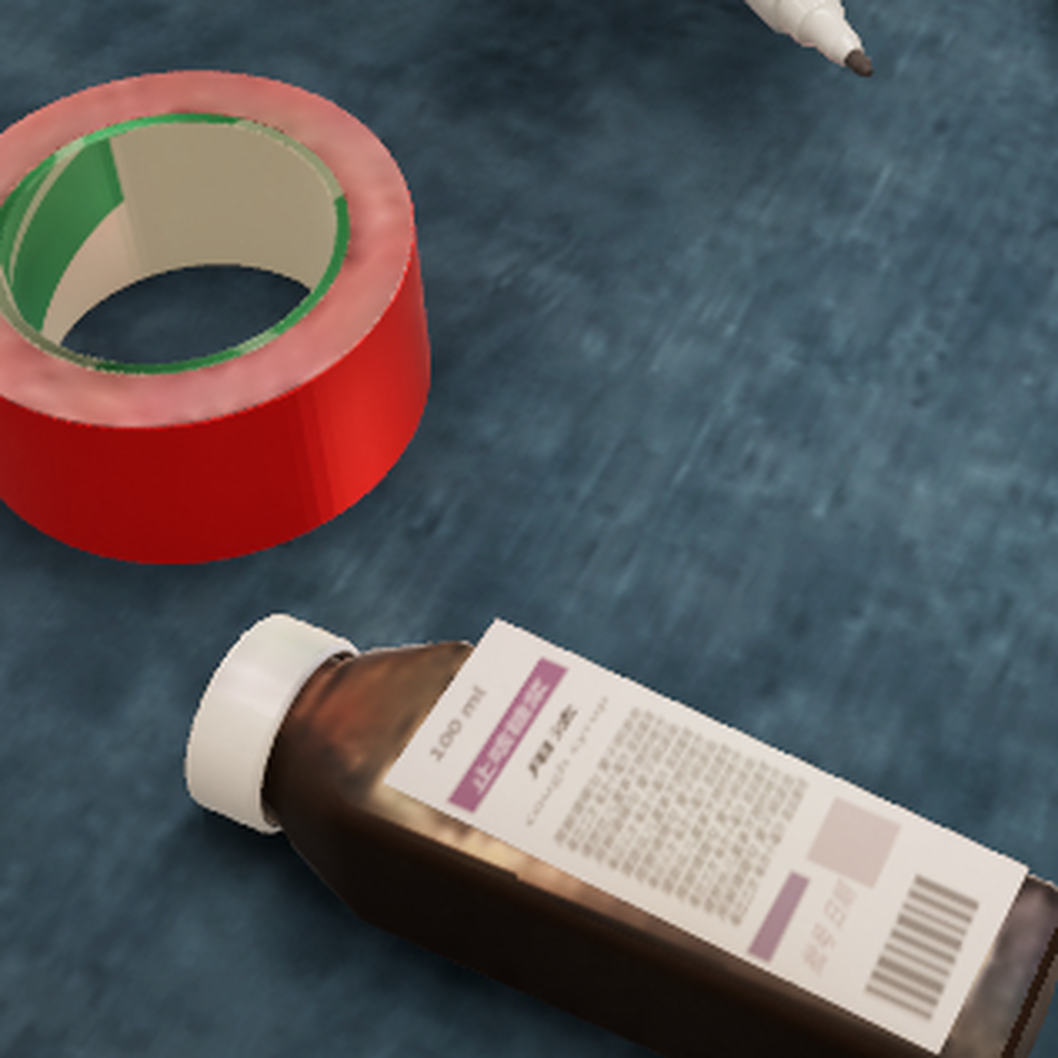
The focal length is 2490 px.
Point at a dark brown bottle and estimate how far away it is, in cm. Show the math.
Position in the image: (755, 919)
Edges: (290, 707), (1034, 1042)
Apparent size = sqrt((1034 - 290)^2 + (1042 - 707)^2) = 816 px
Physical size: about 14.5 cm
Depth = focal length * physical size / apparent size = 2490 * 14.5 / 816 = 44.2 cm
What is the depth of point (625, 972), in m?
0.429
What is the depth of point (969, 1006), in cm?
41.4
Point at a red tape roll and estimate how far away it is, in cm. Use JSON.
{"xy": [165, 458], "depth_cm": 49.5}
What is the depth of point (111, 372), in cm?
49.6
